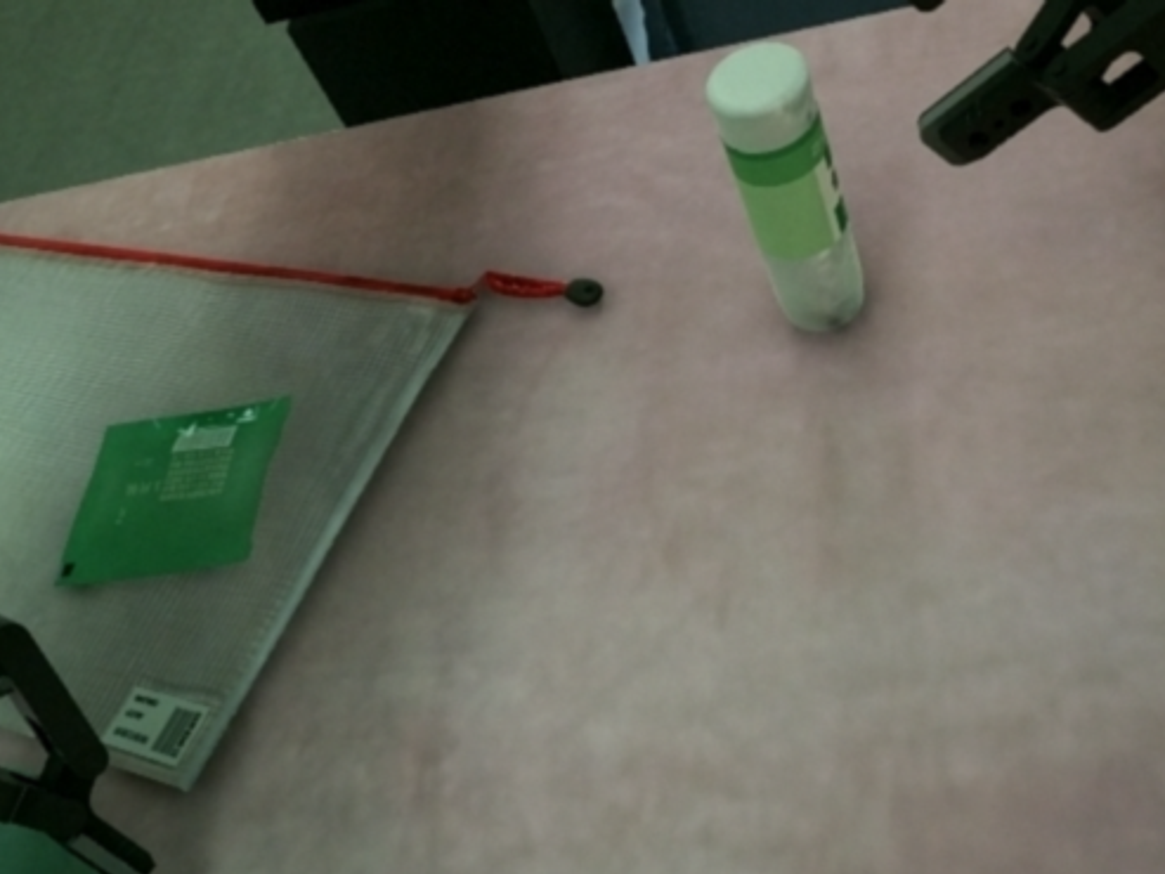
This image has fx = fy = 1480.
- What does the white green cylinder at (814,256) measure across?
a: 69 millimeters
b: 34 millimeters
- b: 34 millimeters
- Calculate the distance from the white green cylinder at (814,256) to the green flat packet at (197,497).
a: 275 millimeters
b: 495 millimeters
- a: 275 millimeters
